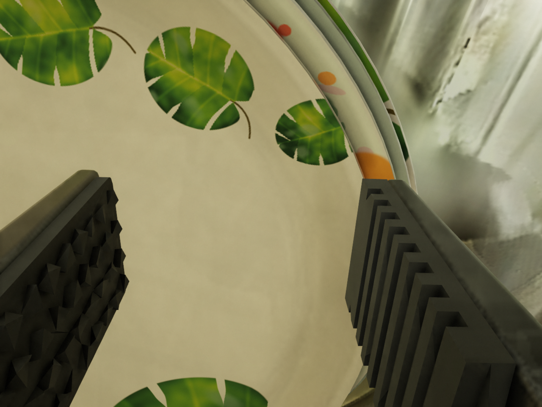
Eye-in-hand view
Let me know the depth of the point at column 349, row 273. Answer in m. Around 0.073 metres.
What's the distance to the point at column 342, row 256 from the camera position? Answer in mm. Around 164 millimetres.
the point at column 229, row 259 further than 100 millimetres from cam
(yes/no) Yes.
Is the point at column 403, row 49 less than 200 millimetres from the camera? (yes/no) Yes.
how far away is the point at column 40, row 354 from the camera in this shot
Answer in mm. Around 44 millimetres.
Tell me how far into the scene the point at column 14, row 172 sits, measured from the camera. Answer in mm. Around 152 millimetres.
